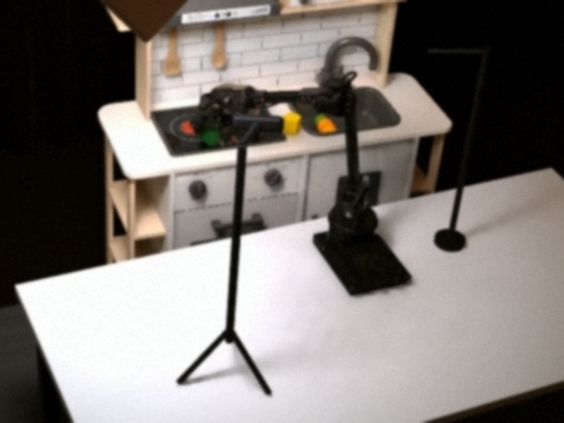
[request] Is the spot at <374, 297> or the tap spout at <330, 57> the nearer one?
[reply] the spot at <374, 297>
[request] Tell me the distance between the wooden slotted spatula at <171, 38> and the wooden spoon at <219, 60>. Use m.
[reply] approx. 0.14 m
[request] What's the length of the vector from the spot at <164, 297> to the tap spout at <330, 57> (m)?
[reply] approx. 0.79 m
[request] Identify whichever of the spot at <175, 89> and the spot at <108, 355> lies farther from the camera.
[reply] the spot at <175, 89>
